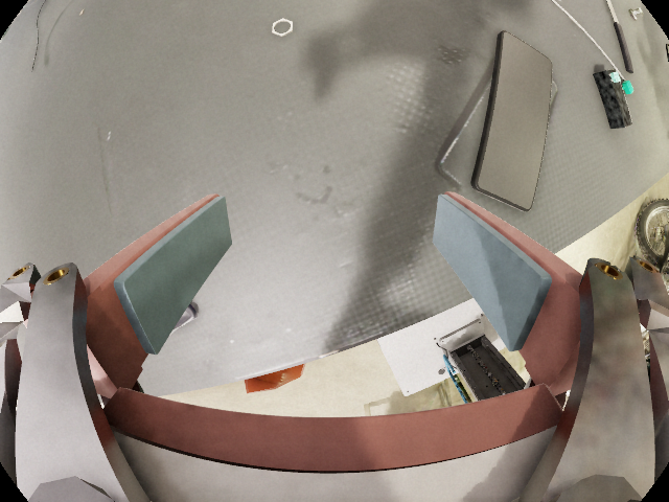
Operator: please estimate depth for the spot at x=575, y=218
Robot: 22.8 cm
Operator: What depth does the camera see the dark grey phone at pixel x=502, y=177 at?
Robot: 20.9 cm
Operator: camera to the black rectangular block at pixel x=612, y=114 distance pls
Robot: 18.2 cm
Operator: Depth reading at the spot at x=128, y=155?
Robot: 21.0 cm
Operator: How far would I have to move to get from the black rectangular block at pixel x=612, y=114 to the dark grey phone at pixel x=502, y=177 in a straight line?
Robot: 22.6 cm
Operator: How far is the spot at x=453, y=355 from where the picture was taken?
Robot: 80.6 cm
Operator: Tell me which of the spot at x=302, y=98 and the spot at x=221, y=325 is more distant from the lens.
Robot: The spot at x=221, y=325
